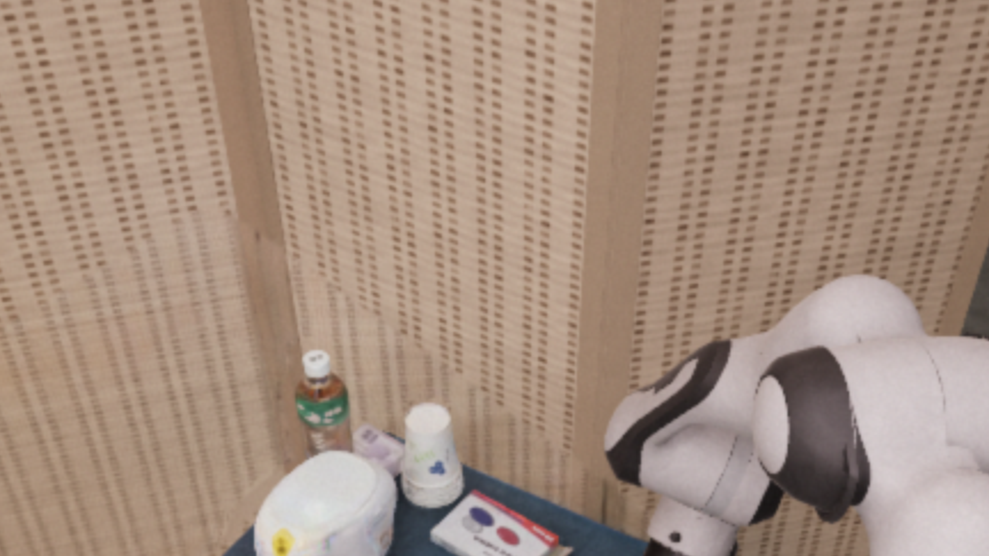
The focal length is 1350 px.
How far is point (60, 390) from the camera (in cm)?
185.5
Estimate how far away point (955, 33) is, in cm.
144.4
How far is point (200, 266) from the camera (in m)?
1.801
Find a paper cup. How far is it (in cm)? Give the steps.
Position in the image: (424, 463)
Edges: (432, 403), (432, 491)
Size in the image = 491 - 403 = 88 px
Real size ~ 10.7 cm
Distance from the camera = focal length * real size / size in the image = 1350 * 10.7 / 88 = 164.1 cm
